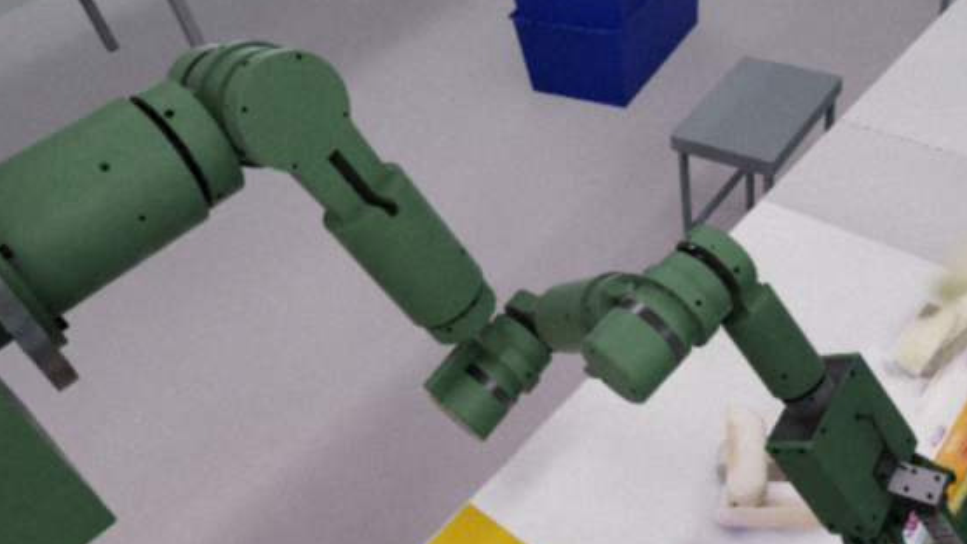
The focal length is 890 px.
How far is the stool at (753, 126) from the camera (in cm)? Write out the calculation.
True size ≈ 40.3 cm
Opposite edges: (681, 201), (809, 69)
Size in pixels = sqrt((809 - 681)^2 + (201 - 69)^2) = 184 px
Depth = focal length * true size / size in pixels = 890 * 40.3 / 184 = 194.9 cm
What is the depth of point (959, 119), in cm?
130.5
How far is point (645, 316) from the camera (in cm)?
55.5
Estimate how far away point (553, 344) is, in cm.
75.6
